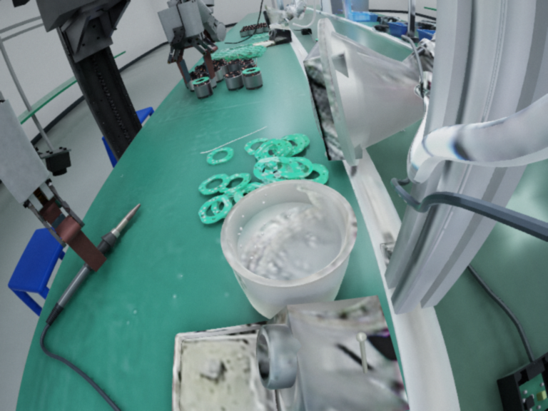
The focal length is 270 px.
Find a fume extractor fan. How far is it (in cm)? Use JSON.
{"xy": [339, 70], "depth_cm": 22.0}
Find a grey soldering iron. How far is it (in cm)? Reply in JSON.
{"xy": [73, 285], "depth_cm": 24.3}
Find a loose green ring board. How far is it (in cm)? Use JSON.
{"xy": [267, 171], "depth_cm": 31.7}
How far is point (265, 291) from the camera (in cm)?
15.3
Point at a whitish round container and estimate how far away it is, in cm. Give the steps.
Pixel: (274, 257)
Endpoints: (228, 262), (357, 226)
Size in pixels = sqrt((357 - 228)^2 + (262 - 226)^2) = 134 px
Real size: about 8.2 cm
Depth = focal length * real size / size in pixels = 270 * 8.2 / 134 = 16.5 cm
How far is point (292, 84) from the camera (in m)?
0.570
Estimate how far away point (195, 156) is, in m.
0.405
